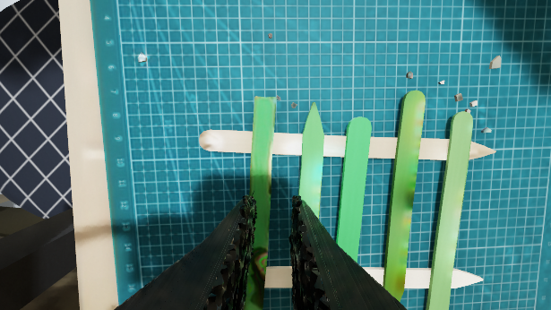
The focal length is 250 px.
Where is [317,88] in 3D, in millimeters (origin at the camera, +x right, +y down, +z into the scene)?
(19, -30, 112)

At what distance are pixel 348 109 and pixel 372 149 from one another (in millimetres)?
21

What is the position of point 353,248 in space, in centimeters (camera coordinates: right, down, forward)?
(3.7, 4.4, 11.7)

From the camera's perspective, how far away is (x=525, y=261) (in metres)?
0.13

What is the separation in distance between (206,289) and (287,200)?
0.241 feet

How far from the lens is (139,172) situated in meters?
0.11

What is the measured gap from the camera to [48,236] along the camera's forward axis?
0.23 metres

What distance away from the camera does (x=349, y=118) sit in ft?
0.38

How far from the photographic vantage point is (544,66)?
0.12 metres

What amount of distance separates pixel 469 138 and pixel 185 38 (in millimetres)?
134

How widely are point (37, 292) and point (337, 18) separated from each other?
12.12 inches

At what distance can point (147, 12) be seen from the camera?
106 mm

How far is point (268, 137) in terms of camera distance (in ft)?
0.36

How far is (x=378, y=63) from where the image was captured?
11.2cm
